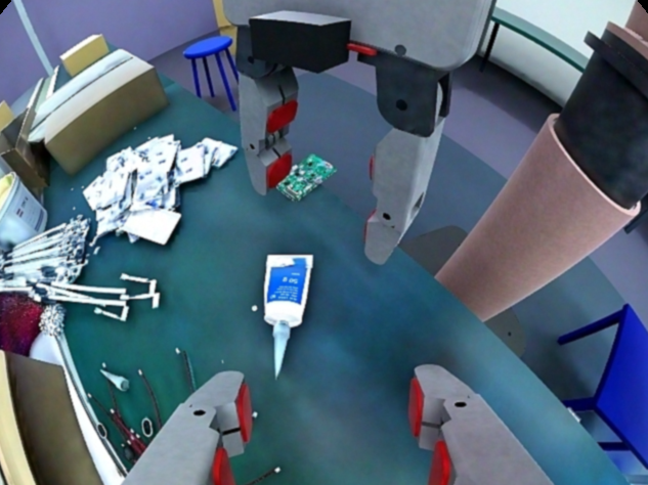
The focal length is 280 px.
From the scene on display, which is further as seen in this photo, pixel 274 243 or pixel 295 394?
pixel 274 243

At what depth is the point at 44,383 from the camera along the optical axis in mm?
162

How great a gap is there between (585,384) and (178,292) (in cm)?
154.9

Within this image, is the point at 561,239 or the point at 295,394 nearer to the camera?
the point at 295,394

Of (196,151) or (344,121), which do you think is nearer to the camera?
(196,151)

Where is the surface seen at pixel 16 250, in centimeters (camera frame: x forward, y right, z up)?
(25.7, -50.1, -0.1)

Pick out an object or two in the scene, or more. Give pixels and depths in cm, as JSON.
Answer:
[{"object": "white rectangular card", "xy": [159, 230], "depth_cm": 29.0}, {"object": "white bucket", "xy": [13, 213], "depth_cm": 23.9}, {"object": "large cardboard box", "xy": [100, 104], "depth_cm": 34.4}]

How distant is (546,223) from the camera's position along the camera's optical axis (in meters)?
0.246

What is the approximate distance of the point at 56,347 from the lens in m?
0.217

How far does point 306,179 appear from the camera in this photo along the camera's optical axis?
0.332 metres

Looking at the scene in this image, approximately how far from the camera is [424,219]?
1185mm

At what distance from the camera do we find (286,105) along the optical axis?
18.7cm

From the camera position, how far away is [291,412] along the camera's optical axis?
0.208 meters

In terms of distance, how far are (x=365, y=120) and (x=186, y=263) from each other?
1.530 metres

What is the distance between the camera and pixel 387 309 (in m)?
0.255

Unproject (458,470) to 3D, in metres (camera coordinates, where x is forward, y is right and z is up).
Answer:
(0.061, 0.043, -0.072)

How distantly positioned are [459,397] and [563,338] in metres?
1.259

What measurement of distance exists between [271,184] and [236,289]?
0.108 metres
